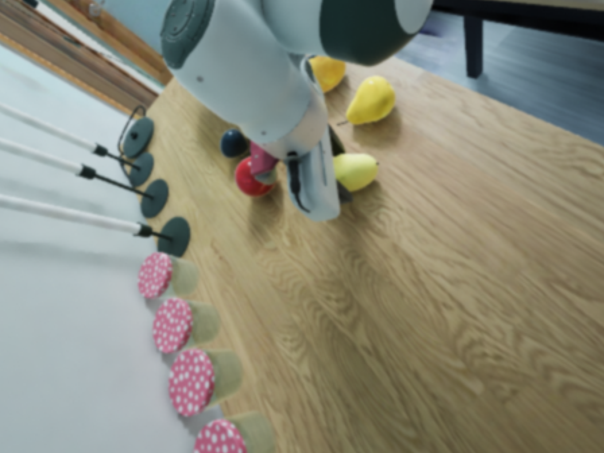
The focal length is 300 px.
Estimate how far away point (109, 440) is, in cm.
36.5
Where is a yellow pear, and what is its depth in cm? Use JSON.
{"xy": [382, 99], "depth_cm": 47.4}
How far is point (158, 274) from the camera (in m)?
0.57
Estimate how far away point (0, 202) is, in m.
0.45
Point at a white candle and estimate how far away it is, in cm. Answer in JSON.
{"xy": [8, 202], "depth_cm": 45.8}
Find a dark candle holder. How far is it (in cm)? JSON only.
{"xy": [178, 228], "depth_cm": 71.0}
